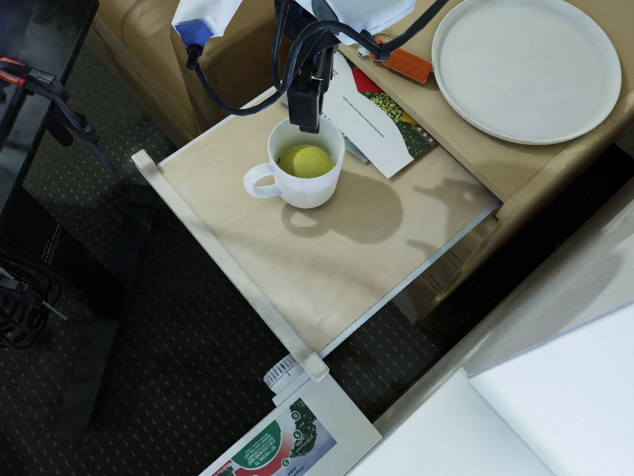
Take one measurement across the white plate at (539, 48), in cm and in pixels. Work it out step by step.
Actual span ≈ 26.1 cm
Opposite edges: (433, 72), (621, 72)
Span in pixels = 621 − 433 = 188 px
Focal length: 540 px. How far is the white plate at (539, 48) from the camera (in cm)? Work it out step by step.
Distance = focal length × actual span ÷ span in pixels = 540 × 26.1 ÷ 188 = 75.0 cm
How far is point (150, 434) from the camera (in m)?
1.255
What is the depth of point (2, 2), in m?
0.795
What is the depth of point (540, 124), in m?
0.735
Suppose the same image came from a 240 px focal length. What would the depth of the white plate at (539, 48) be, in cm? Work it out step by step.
Distance = focal length × actual span ÷ span in pixels = 240 × 26.1 ÷ 188 = 33.3 cm
